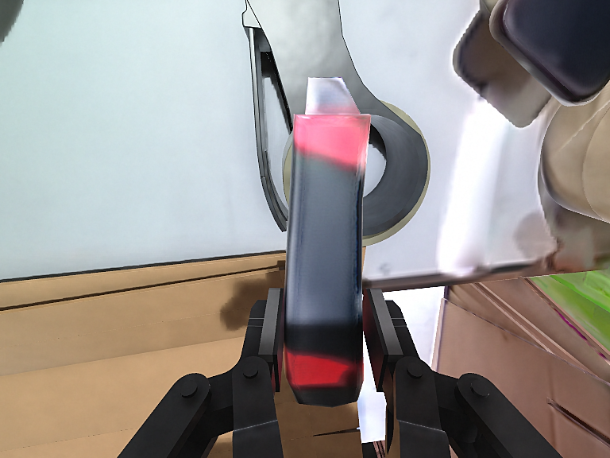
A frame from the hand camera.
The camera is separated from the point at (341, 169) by 4.3 inches.
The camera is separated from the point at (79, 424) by 12.9 inches.
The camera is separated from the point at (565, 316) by 9.8 inches.
